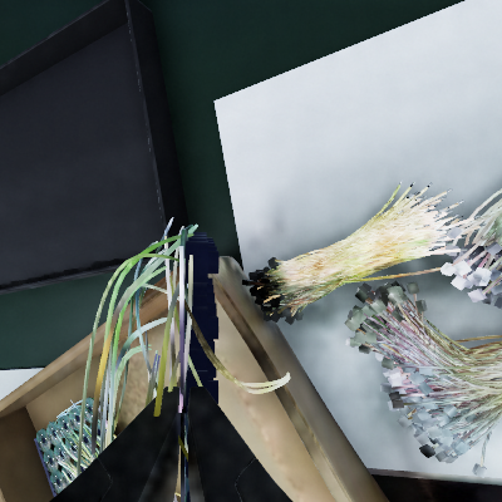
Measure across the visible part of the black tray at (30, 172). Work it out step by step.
True size ~ 19.5 cm
Edge pixels: (26, 49), (67, 280)
Size in pixels = sqrt((67 - 26)**2 + (280 - 49)**2) = 235 px
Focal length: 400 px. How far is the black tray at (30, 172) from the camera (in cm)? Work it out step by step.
Depth = focal length * true size / size in pixels = 400 * 19.5 / 235 = 33.2 cm
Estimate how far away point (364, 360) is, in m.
0.237
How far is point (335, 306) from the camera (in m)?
0.243
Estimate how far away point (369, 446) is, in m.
0.237
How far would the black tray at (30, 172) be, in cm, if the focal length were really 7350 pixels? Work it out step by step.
Depth = focal length * true size / size in pixels = 7350 * 19.5 / 235 = 609.9 cm
